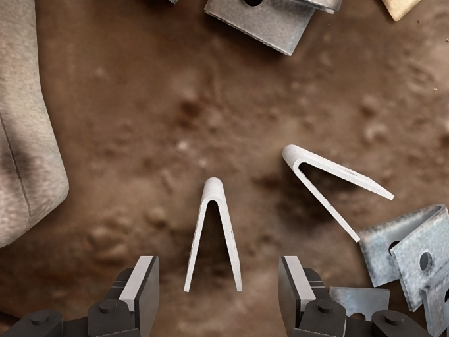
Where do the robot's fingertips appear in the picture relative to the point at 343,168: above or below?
The robot's fingertips appear below the point at 343,168 in the picture.
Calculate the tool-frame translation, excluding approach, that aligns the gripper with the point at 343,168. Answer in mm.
Move 55 mm to the right and 42 mm up.
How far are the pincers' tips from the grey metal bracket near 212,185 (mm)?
The grey metal bracket near 212,185 is 39 mm away.
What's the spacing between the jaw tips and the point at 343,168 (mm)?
I'd put it at 72 mm.
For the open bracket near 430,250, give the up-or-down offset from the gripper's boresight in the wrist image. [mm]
7 mm up relative to the gripper axis.
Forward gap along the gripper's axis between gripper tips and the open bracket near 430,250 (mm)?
About 15 mm along the axis.
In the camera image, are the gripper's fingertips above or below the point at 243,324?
In the camera image, the gripper's fingertips are above the point at 243,324.
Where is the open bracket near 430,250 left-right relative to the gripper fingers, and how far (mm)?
Something like 92 mm to the right.
